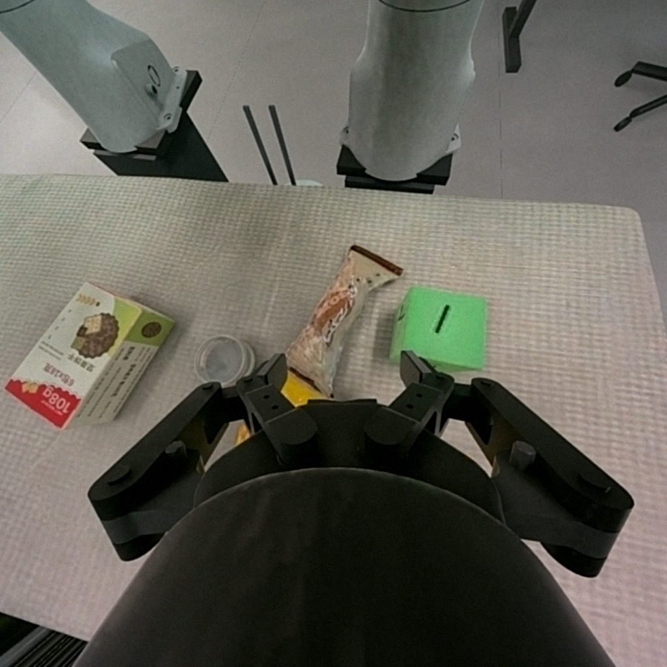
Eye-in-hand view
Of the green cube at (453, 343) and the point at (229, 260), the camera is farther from the point at (229, 260).
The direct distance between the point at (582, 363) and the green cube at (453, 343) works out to 19.0 cm.
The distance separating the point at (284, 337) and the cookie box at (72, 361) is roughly 24.0 cm.
